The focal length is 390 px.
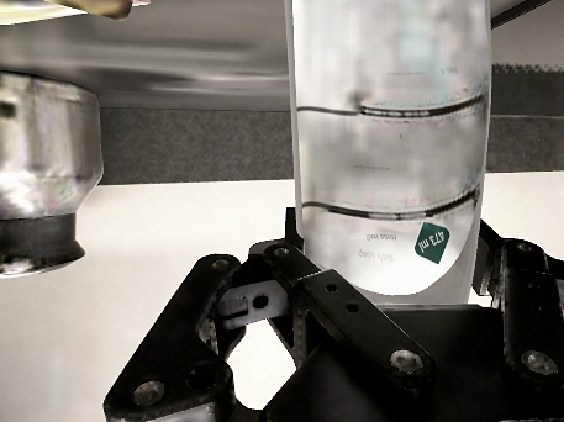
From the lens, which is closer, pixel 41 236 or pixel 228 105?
pixel 41 236

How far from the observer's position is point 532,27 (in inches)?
9.77

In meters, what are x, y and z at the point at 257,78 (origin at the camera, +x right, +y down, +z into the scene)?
(-0.024, -0.131, 0.383)

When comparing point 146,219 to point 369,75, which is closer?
point 369,75

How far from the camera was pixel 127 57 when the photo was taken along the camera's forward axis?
1.027ft

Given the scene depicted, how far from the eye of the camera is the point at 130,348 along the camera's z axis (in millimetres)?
556

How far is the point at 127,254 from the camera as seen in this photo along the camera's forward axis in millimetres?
547

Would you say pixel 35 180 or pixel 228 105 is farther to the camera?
pixel 228 105

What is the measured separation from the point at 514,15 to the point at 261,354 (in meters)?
0.540

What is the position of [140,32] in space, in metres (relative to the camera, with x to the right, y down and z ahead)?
(-0.094, -0.119, 0.263)

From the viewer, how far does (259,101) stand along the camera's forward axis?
0.496 metres

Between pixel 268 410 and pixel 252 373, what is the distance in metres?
0.575

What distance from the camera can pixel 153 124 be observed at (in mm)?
522

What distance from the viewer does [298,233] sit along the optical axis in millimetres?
140

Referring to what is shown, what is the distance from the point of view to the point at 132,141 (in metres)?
0.517

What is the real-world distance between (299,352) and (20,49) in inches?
12.24

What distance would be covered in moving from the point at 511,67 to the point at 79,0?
0.343 meters
